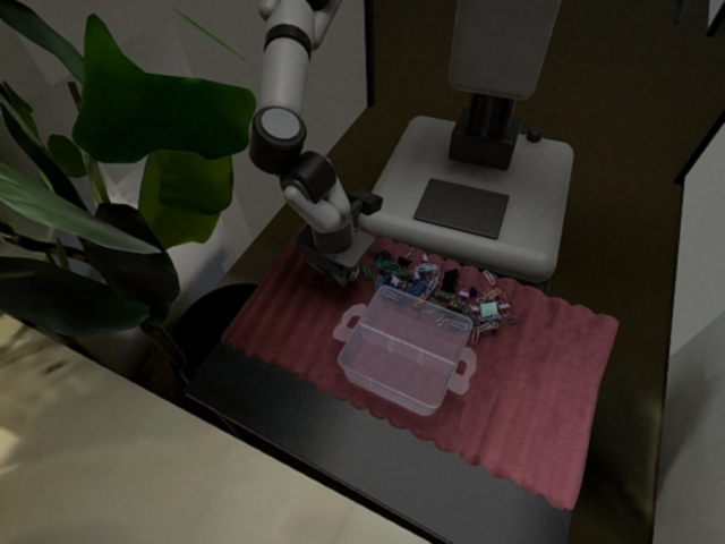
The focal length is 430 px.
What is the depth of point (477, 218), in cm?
100.5
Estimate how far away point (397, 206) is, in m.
1.047
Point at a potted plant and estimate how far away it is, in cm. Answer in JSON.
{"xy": [125, 248], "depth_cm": 26.1}
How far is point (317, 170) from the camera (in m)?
0.529
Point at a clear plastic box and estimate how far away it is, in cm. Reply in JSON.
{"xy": [411, 331], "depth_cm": 64.2}
